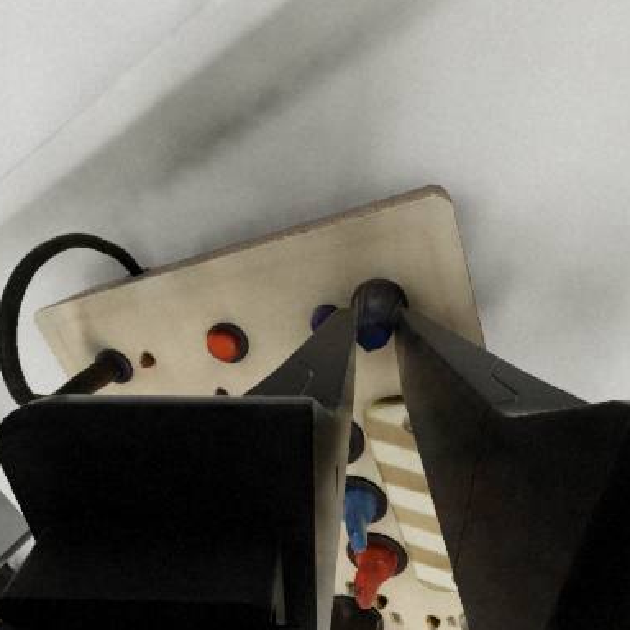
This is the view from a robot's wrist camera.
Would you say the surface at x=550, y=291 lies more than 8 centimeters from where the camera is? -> Yes
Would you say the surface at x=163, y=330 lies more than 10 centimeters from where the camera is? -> Yes
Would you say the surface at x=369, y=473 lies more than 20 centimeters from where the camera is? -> No
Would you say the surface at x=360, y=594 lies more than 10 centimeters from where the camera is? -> Yes
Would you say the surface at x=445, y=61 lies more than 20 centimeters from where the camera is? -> No
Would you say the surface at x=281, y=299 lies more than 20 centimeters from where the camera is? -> No
